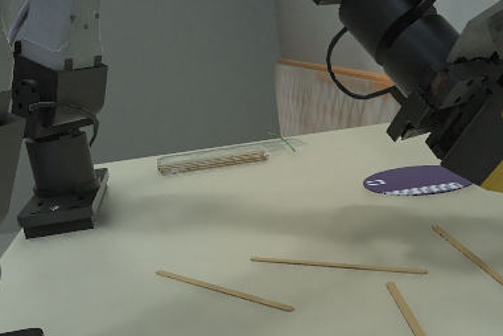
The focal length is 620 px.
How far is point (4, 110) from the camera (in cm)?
21.9
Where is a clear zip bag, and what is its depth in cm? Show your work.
Pixel: (193, 163)
Endpoints: (158, 171), (299, 139)
Size in pixels = √((299 − 158)² + (171 − 139)²) = 145 px
True size ≈ 20.8 cm
Depth = focal length × true size / size in pixels = 620 × 20.8 / 145 = 88.9 cm
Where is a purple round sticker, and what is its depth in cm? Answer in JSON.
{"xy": [431, 177], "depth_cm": 64.9}
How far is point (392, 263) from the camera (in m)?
0.442
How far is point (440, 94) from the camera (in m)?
0.389
